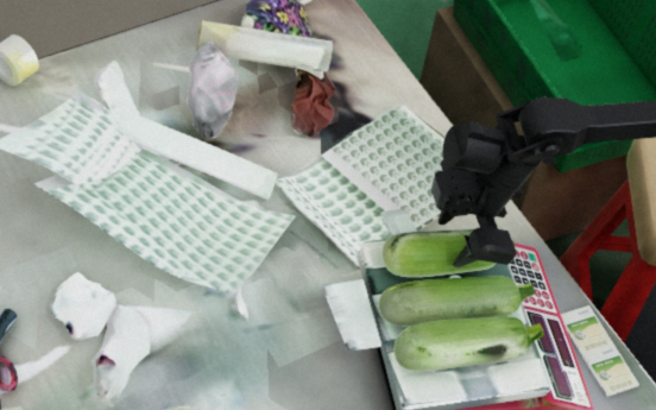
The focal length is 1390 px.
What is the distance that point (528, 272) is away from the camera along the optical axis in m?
2.126

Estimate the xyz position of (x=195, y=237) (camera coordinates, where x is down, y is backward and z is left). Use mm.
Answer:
(49, -2122, 202)

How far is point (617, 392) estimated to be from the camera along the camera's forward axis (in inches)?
81.69

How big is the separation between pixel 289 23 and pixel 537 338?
76.7cm

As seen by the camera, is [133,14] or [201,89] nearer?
[201,89]

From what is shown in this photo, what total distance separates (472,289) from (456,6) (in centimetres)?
137.8

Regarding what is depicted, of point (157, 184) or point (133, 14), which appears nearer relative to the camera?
point (157, 184)

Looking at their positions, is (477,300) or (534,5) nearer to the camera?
(477,300)

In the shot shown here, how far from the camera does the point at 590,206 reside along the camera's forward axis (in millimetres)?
3248

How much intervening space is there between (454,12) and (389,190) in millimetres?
1093

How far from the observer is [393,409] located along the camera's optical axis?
199.1cm

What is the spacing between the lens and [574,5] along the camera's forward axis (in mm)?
3319

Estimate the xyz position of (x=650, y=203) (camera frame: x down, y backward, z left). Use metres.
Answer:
(-0.002, -2.661, -0.618)

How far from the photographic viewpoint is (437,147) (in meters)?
2.329

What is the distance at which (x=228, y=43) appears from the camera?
231.6 centimetres

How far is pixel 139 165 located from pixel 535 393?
2.302 feet

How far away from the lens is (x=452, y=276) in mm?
2045
